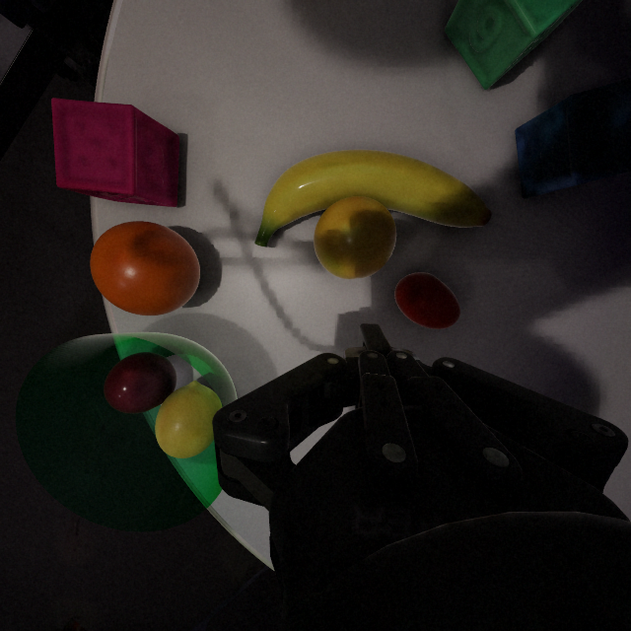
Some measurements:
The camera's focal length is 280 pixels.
> In this picture, how far from the camera is the round yellow fruit seen at column 352, row 251 (millimeters)?
189 millimetres, roughly.
> Pick the farther one: the surface at column 441, row 265 or the blue block seen at column 572, row 136.
I'd go with the surface at column 441, row 265.
> How far into the scene is the yellow banana seen at column 328, row 170, counting from the camera (millimeters)?
Somewhere near 198 millimetres.
